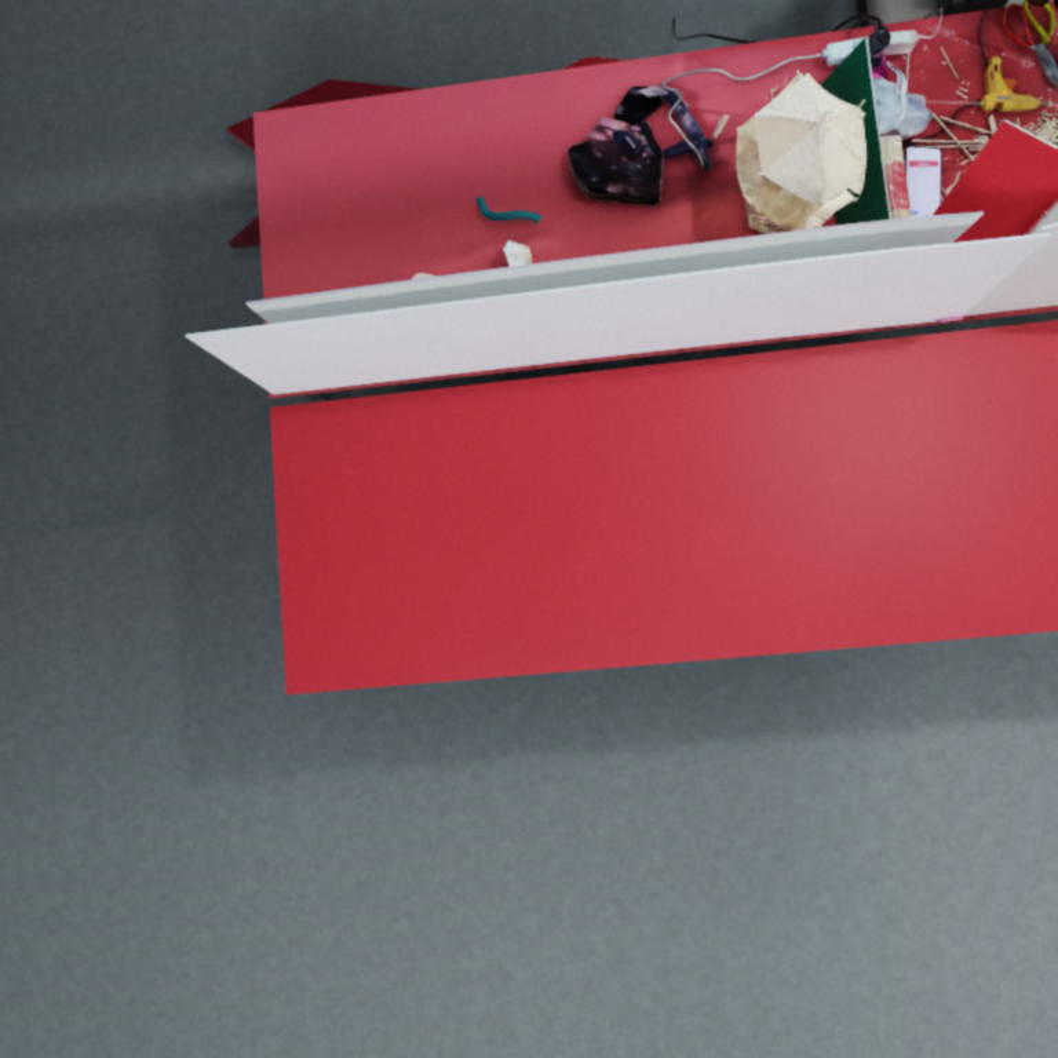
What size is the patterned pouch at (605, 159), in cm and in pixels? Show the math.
Real size: about 20.2 cm
Opposite edges: (569, 156), (663, 165)
Apparent size = sqrt((663 - 569)^2 + (165 - 156)^2) = 94 px
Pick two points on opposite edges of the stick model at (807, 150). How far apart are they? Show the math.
Real size: about 24.2 cm
Opposite edges: (735, 153), (866, 149)
Apparent size = sqrt((866 - 735)^2 + (153 - 149)^2) = 131 px
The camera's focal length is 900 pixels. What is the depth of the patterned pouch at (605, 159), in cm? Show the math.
Depth = focal length * real size / apparent size = 900 * 20.2 / 94 = 193.4 cm
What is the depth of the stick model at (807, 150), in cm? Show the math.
Depth = focal length * real size / apparent size = 900 * 24.2 / 131 = 166.3 cm
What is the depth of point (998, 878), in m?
2.386
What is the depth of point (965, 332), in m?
1.829
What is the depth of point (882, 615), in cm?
179.0
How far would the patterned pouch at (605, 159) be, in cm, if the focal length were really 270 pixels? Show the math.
Depth = focal length * real size / apparent size = 270 * 20.2 / 94 = 58.0 cm
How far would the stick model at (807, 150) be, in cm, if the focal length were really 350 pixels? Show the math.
Depth = focal length * real size / apparent size = 350 * 24.2 / 131 = 64.7 cm
